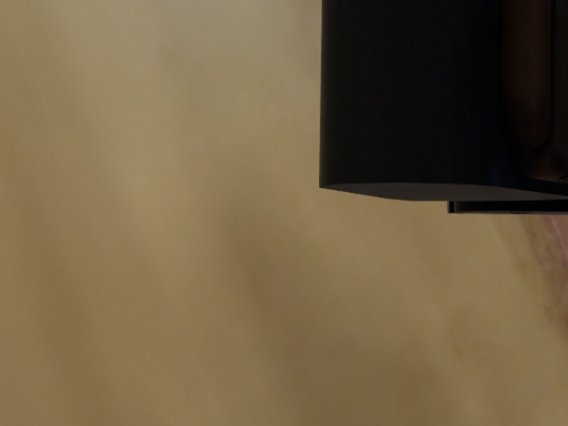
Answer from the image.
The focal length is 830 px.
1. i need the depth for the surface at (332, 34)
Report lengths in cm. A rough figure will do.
5 centimeters
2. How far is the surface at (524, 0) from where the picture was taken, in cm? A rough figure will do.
5 centimeters
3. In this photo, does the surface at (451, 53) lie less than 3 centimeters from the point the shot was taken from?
no
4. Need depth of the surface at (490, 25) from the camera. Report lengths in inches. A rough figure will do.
2 inches
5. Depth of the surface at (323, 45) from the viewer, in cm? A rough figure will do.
5 centimeters
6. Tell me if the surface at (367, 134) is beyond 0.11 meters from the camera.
no
